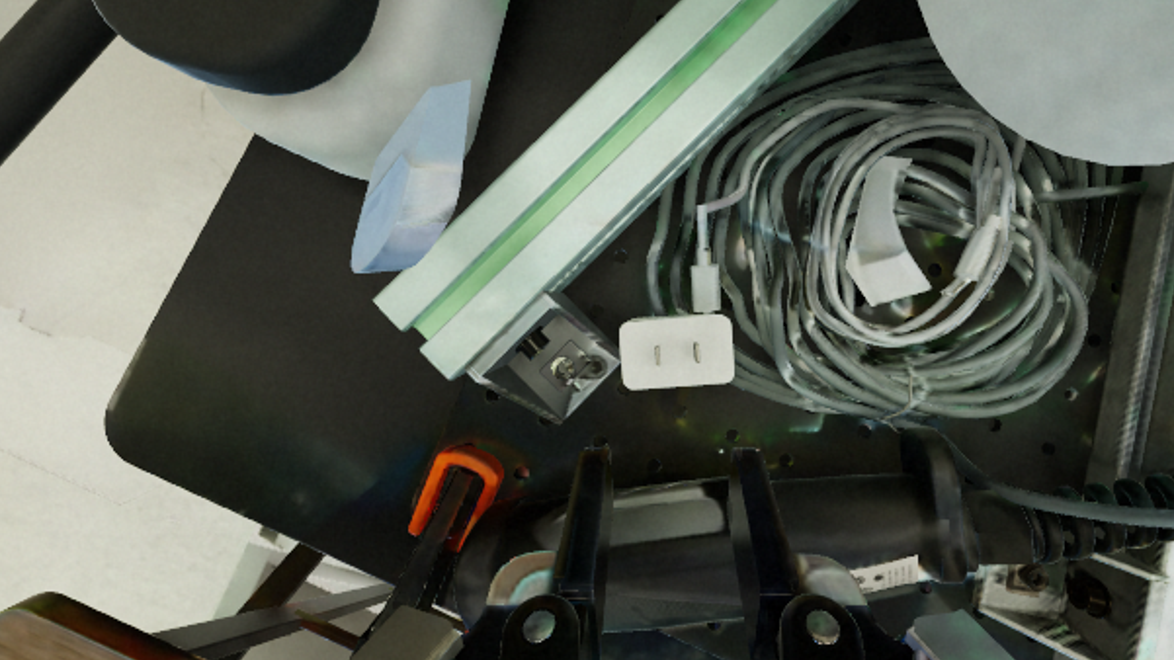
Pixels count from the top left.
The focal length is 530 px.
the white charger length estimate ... 3.7cm
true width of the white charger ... 2.3cm
